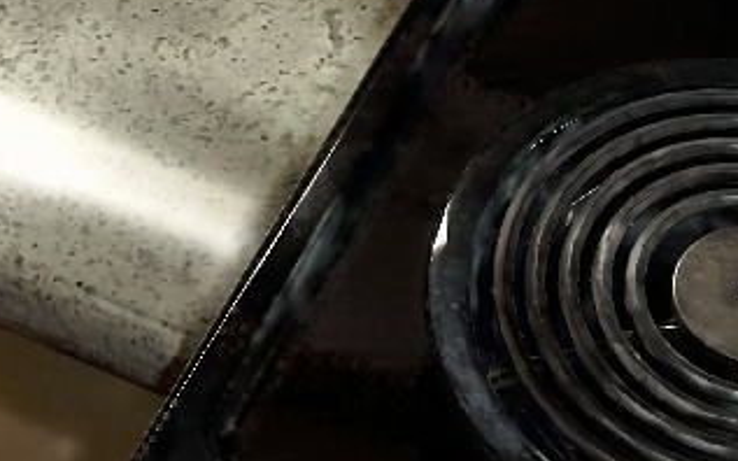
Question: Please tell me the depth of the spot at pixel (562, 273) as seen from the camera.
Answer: 103.1 cm.

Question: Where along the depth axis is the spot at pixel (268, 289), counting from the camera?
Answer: 102.0 cm.

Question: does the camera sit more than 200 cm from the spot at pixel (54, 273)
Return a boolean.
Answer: False

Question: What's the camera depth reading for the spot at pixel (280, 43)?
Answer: 117.1 cm.

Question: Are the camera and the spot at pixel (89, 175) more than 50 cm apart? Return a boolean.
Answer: True

